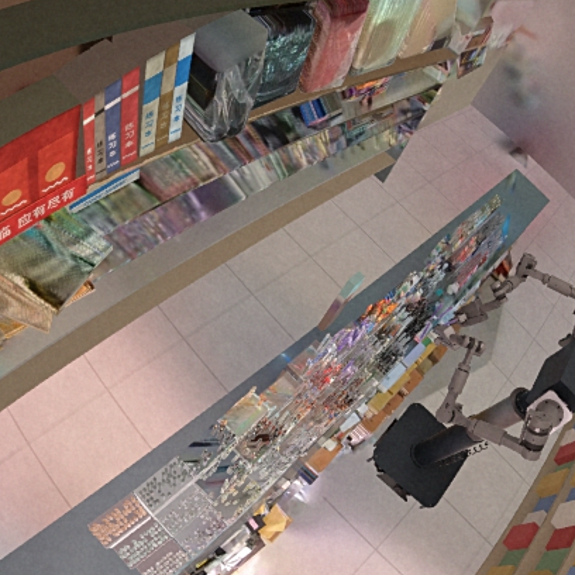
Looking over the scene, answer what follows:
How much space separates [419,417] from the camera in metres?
2.75

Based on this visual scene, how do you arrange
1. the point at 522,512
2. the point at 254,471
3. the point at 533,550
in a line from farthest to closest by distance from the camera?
the point at 522,512 → the point at 533,550 → the point at 254,471

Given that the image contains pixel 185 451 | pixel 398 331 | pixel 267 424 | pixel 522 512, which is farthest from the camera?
pixel 522 512

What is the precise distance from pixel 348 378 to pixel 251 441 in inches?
17.36

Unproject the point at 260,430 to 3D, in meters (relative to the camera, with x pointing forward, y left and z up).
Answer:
(1.415, 0.090, -0.453)

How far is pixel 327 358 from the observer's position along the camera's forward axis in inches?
63.12

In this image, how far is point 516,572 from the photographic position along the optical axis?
2.02m

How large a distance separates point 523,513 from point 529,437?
1.84 meters

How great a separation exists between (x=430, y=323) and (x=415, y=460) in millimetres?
967

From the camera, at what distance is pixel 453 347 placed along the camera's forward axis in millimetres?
1723

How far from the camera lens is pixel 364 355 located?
68.42 inches

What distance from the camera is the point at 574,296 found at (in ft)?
5.79

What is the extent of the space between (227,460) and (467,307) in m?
1.18

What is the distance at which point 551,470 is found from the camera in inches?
112.51

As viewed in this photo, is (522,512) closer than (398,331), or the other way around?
(398,331)

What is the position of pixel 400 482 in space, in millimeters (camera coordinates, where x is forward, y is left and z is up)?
(2484, -654, -1150)

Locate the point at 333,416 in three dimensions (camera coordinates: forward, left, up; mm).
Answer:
(1597, -161, -461)

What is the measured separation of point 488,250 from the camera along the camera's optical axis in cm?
239.3

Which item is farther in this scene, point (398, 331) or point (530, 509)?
point (530, 509)

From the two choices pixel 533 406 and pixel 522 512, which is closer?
pixel 533 406

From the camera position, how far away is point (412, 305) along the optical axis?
1.99 meters

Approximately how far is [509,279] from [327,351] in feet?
2.90

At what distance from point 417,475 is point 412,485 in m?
0.07
